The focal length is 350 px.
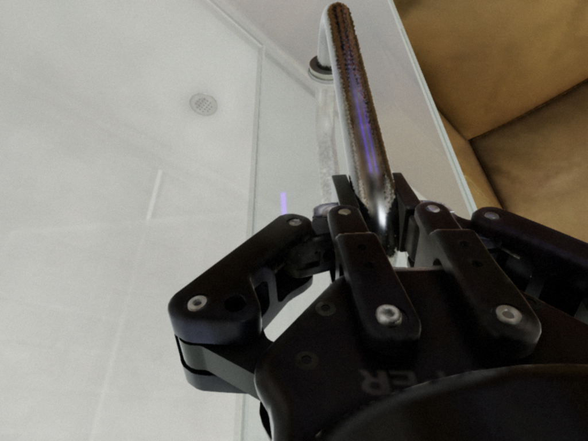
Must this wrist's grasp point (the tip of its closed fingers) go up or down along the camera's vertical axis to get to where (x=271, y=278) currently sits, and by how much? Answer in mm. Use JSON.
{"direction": "down", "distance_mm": 32}

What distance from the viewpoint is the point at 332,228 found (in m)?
0.116

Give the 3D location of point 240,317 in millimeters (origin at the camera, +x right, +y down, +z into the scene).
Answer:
(-12, 23, 81)

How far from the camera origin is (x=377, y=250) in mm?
95

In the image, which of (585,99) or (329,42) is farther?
(585,99)

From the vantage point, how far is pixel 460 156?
2.741ft

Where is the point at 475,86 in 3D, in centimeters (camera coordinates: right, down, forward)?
(44.5, -32.9, 85.0)

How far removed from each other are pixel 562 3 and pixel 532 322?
35.95 inches

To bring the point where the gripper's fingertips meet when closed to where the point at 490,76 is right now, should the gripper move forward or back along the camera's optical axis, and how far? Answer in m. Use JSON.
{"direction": "forward", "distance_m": 0.656}

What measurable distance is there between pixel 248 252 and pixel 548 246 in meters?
0.089

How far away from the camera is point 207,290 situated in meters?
0.089

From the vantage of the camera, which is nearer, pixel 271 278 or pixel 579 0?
pixel 271 278

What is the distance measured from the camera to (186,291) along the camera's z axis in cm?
8.9

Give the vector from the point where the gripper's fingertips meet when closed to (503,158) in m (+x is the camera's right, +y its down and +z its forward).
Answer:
(0.553, -0.161, 0.798)

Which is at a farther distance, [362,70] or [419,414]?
[362,70]

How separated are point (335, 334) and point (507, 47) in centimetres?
92.3

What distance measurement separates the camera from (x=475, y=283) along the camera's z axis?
82 mm

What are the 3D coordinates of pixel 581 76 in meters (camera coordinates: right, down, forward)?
(0.703, -0.351, 0.845)

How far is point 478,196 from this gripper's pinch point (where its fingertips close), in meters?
0.776

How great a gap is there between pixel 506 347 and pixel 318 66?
26.4 cm

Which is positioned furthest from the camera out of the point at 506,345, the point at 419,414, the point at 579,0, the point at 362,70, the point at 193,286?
the point at 579,0

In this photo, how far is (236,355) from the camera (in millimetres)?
82

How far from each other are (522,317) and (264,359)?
0.055 meters

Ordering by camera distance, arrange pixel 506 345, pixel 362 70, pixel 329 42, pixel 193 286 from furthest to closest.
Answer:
pixel 329 42 > pixel 362 70 > pixel 193 286 > pixel 506 345

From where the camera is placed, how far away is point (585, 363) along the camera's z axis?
0.070 m

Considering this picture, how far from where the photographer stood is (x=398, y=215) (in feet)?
0.462
